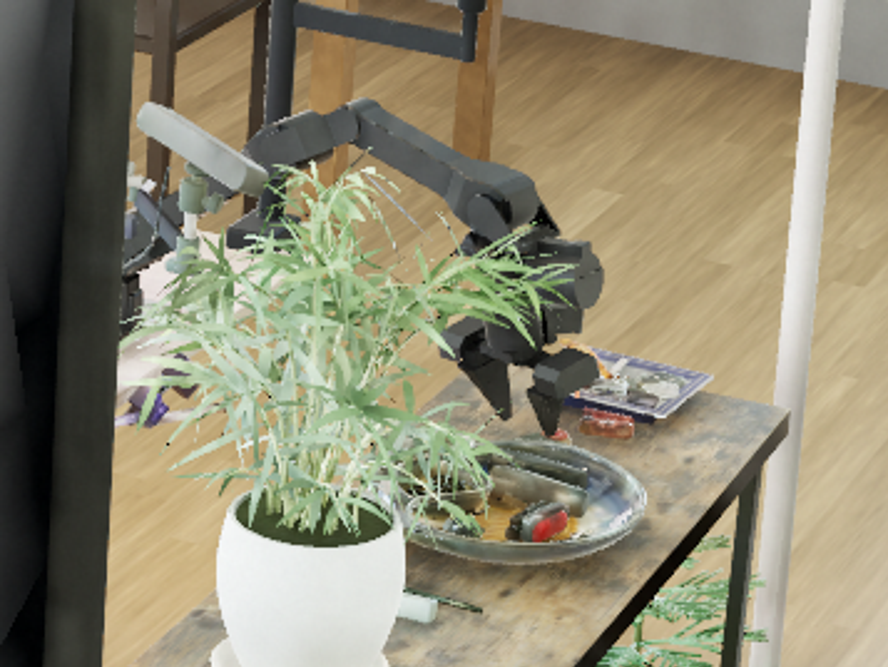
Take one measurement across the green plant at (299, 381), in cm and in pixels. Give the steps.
True size ≈ 34.6 cm
Edge pixels: (175, 279), (479, 529)
Size in pixels = sqrt((479 - 175)^2 + (529 - 279)^2) = 394 px
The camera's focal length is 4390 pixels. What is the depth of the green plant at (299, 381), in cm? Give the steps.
Depth = focal length * true size / size in pixels = 4390 * 34.6 / 394 = 385.5 cm
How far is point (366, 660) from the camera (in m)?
3.963
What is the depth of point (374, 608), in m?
3.925
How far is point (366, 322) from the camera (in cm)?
388.3
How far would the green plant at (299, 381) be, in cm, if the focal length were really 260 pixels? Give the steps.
Depth = focal length * true size / size in pixels = 260 * 34.6 / 394 = 22.8 cm
